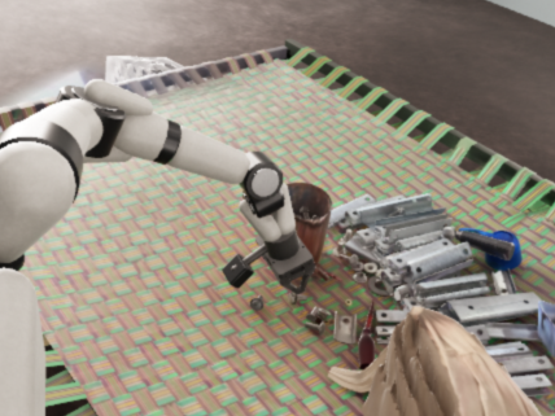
<question>Is the spot at pixel (69,106) or is the small bracket at pixel (342,332) the farther one from the camera?</question>
<answer>small bracket at pixel (342,332)</answer>
<question>what is distance of the spot at pixel (425,293) to the camera
[cm]</question>
<answer>117.6</answer>
<question>How far is the spot at pixel (22,350) from me, looking through this camera? [cm]</question>
<answer>50.3</answer>
<question>What distance separates the spot at pixel (69,106) from the spot at pixel (22,350)? [cm]</question>
<answer>33.9</answer>
<question>How far from the camera would you say the spot at pixel (435,237) is? [cm]</question>
<answer>129.9</answer>
<question>How far away does the spot at pixel (315,208) sit from the point where this was shot? [cm]</question>
<answer>129.2</answer>
<question>Estimate the distance between the camera and the spot at pixel (355,211). [cm]</question>
<answer>136.3</answer>
